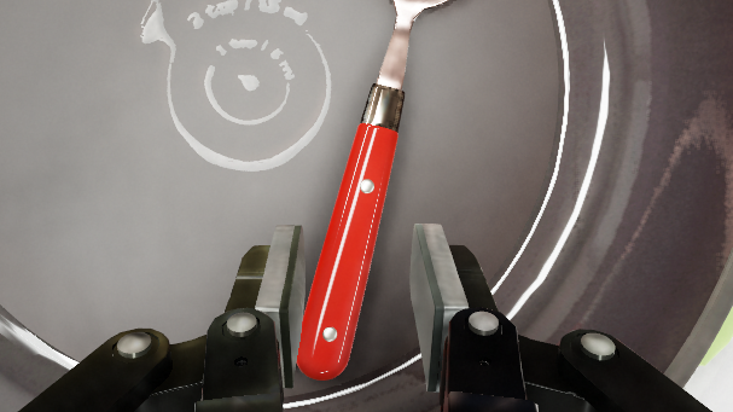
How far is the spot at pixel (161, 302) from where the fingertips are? 3.3 inches.
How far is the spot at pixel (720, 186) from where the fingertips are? 4.5 inches.
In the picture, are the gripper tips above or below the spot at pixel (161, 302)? Above.
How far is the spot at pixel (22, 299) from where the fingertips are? 4.7 inches.
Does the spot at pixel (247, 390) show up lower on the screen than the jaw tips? Yes.
